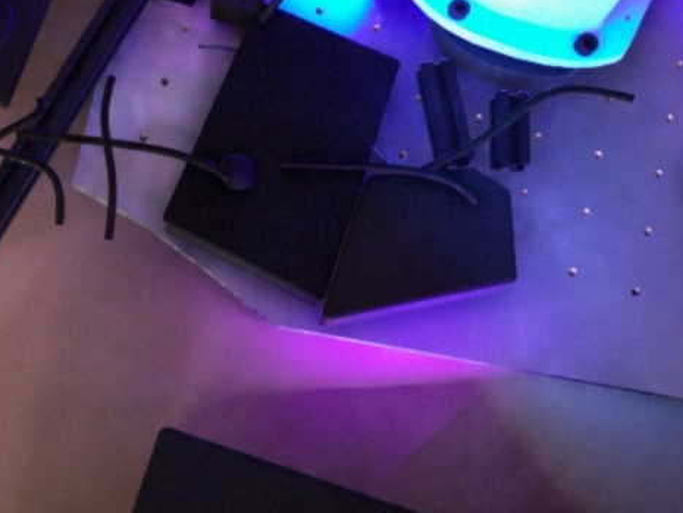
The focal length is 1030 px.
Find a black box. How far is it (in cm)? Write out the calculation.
Pixel: (332, 106)
Edge pixels: (238, 268), (339, 35)
Apparent size = √((339 - 238)² + (268 - 35)²) = 254 px
Real size ≈ 16.1 cm
Depth = focal length · real size / apparent size = 1030 · 16.1 / 254 = 65.3 cm
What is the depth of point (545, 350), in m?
0.623
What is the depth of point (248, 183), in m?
0.613
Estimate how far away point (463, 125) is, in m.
0.638
